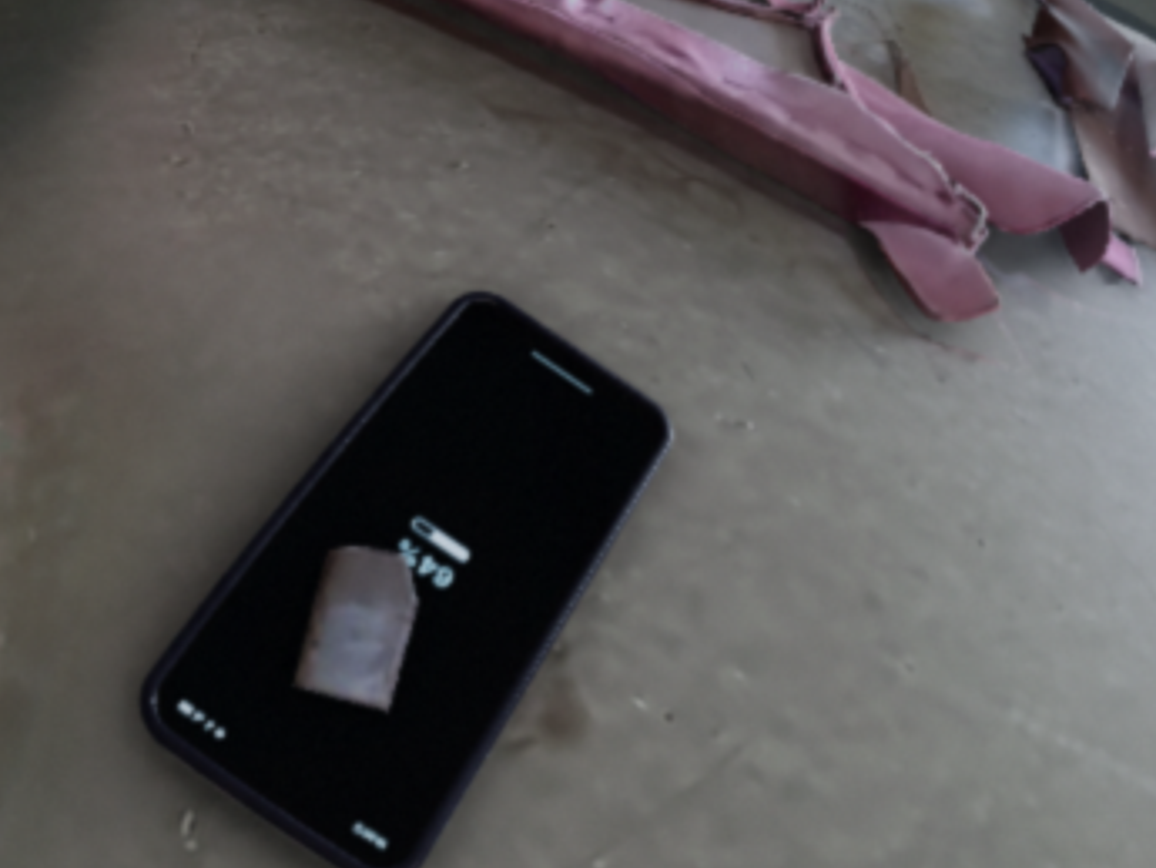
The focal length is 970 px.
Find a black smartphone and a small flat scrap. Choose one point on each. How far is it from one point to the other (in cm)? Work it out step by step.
Black smartphone: at (460, 430), depth ~ 27.9 cm
Small flat scrap: at (353, 618), depth ~ 23.3 cm
Difference in the image plane ~ 5.2 cm
Depth difference = 27.9 - 23.3 = 4.6 cm
Total distance = sqrt(difference in the image plane**2 + depth difference**2) = sqrt(5.2**2 + 4.6**2) = 6.9 cm
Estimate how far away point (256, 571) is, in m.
0.236
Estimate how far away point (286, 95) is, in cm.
32.3
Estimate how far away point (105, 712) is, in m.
0.213
